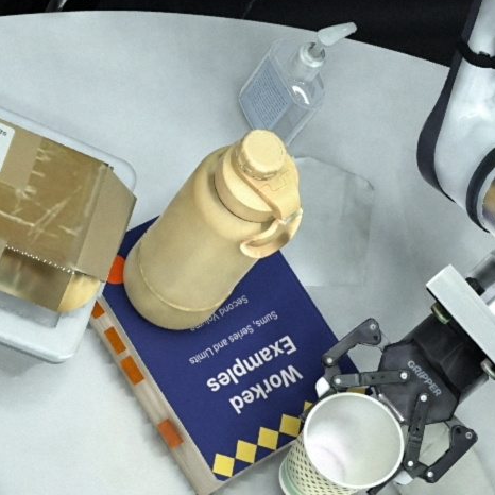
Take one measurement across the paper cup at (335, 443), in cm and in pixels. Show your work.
Physical span ≈ 9.4 cm
Edges: (294, 443), (403, 443)
Span in the image = 403 - 294 = 109 px
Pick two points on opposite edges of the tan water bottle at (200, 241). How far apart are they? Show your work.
Physical span ≈ 8.9 cm
Edges: (162, 211), (243, 276)
Span in the image = sqrt((243 - 162)^2 + (276 - 211)^2) = 104 px
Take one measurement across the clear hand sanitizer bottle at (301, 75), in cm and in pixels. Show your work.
Physical span ≈ 6.9 cm
Edges: (266, 51), (326, 92)
Span in the image = sqrt((326 - 266)^2 + (92 - 51)^2) = 73 px
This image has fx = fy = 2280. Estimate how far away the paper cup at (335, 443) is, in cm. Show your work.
Distance = focal length * physical span / span in the image = 2280 * 9.4 / 109 = 196.6 cm
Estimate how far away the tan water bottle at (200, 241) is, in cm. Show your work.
Distance = focal length * physical span / span in the image = 2280 * 8.9 / 104 = 195.1 cm
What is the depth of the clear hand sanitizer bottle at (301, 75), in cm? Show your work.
Distance = focal length * physical span / span in the image = 2280 * 6.9 / 73 = 215.5 cm
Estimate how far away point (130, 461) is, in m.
2.030
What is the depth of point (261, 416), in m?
2.042
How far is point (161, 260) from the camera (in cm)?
196.5
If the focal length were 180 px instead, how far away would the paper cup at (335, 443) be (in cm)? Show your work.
Distance = focal length * physical span / span in the image = 180 * 9.4 / 109 = 15.5 cm
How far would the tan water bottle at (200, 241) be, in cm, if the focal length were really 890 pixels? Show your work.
Distance = focal length * physical span / span in the image = 890 * 8.9 / 104 = 76.2 cm
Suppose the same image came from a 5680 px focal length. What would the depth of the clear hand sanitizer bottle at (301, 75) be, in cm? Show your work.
Distance = focal length * physical span / span in the image = 5680 * 6.9 / 73 = 536.9 cm
